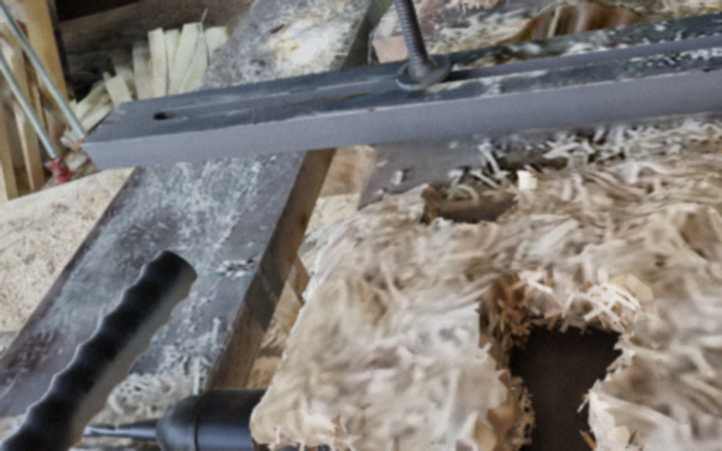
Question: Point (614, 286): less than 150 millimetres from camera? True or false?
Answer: False.

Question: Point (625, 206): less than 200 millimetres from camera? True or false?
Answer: False.

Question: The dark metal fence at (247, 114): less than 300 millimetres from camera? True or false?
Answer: False.

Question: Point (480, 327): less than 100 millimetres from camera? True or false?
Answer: False.

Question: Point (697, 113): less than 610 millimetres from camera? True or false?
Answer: True.

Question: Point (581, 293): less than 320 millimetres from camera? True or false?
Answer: True.

